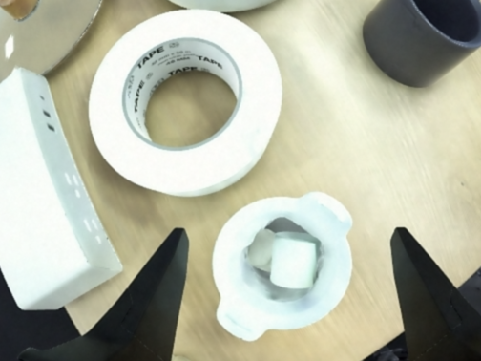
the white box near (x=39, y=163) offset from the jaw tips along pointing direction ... 5.4 centimetres.
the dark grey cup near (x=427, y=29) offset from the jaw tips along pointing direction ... 14.2 centimetres.
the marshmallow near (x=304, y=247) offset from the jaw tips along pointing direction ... 2.6 centimetres.
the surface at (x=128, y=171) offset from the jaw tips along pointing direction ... 6.1 centimetres.
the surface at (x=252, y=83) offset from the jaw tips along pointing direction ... 11.3 centimetres.
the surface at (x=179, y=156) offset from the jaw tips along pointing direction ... 7.2 centimetres.
